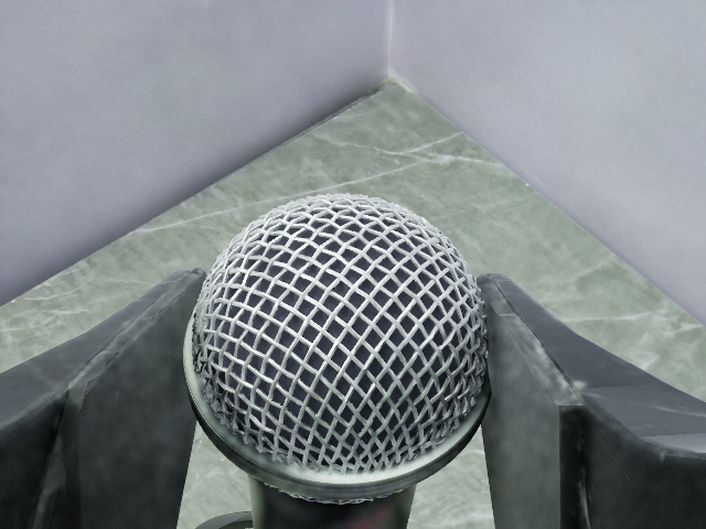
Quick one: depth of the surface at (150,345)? About 11.5 cm
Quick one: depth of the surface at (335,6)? About 87.2 cm
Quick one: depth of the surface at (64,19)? About 67.2 cm
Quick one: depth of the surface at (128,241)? About 83.8 cm
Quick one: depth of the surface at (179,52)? About 77.4 cm
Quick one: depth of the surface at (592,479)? About 8.2 cm
